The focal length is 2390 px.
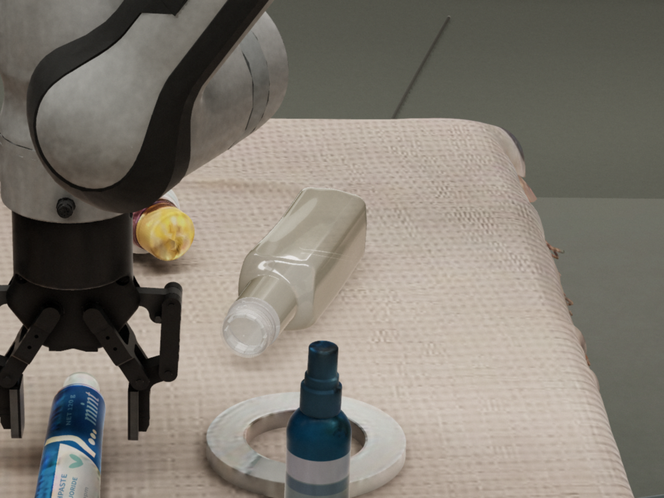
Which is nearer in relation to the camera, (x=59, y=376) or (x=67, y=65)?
(x=67, y=65)

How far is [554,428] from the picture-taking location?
1.64m

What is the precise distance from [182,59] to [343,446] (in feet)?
0.88

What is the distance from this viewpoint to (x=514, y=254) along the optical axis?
6.239 feet

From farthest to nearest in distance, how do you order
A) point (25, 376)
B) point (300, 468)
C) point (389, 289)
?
point (389, 289)
point (25, 376)
point (300, 468)

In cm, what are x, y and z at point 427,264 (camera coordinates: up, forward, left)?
(-1.2, 187.8, -7.5)

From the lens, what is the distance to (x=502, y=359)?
173.2 cm

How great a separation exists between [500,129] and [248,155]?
0.25 m

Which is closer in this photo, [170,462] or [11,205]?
[11,205]

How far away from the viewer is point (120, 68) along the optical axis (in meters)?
1.28

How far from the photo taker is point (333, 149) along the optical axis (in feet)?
6.86

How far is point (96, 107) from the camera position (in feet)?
4.24

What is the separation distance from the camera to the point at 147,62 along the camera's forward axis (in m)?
1.28

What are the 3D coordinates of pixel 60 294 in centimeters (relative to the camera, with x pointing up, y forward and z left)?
(-2.9, 149.8, 17.0)

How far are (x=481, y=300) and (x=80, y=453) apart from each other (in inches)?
16.17

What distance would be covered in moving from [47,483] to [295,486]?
18.5 cm

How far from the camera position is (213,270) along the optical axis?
6.083 feet
